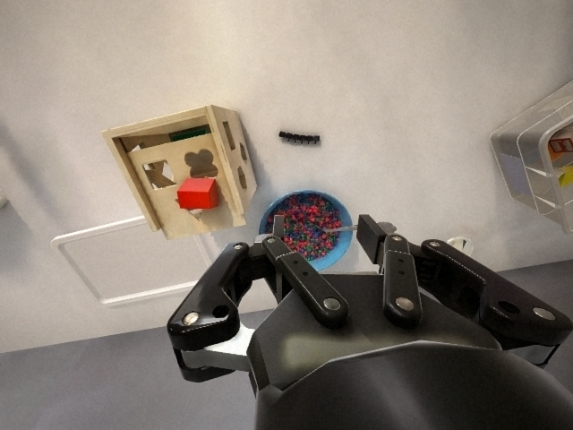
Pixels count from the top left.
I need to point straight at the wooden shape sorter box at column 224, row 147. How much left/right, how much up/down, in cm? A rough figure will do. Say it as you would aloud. ten centimetres to the left / five centimetres up
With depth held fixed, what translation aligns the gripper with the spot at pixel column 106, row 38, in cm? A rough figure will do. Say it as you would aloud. thirty-one centimetres to the left / twenty centimetres up
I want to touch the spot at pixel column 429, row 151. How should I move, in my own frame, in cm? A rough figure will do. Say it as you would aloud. twenty-five centimetres to the right / three centimetres up / twenty-six centimetres forward
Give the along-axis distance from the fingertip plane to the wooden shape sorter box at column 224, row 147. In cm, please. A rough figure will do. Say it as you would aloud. twelve centimetres
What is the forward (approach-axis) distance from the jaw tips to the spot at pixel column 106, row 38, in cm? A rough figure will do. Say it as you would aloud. twenty-six centimetres
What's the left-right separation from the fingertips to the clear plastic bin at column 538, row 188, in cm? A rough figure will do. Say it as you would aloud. thirty-nine centimetres to the right
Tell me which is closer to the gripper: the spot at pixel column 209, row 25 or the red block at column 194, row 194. the red block at column 194, row 194
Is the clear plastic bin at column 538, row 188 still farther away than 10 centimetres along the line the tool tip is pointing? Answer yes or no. yes
